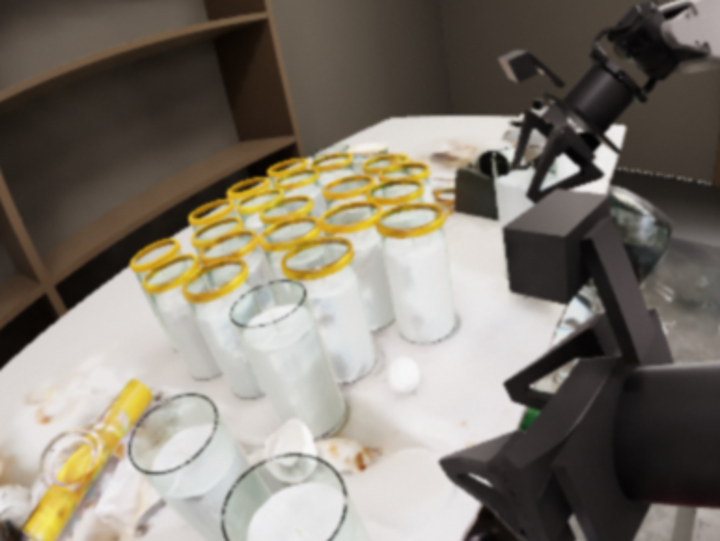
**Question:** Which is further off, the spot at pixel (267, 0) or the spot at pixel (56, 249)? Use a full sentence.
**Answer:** Depth comparison of the spot at pixel (267, 0) and the spot at pixel (56, 249): the farther is the spot at pixel (267, 0).

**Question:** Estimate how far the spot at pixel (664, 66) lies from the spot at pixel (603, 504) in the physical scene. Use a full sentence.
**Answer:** The actual distance between the spot at pixel (603, 504) and the spot at pixel (664, 66) is close to 0.43 m.

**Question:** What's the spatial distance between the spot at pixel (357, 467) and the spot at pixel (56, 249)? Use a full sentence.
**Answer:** Taking depth into account, the spot at pixel (357, 467) and the spot at pixel (56, 249) are 1.33 m apart.

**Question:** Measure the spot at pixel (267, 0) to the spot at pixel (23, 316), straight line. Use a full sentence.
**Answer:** A string stretched from the spot at pixel (267, 0) to the spot at pixel (23, 316) would measure 1.36 m.

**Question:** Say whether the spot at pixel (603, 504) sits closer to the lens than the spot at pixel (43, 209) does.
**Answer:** yes

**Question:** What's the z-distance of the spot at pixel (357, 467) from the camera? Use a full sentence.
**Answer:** The distance between the lens and the spot at pixel (357, 467) is 0.37 m.

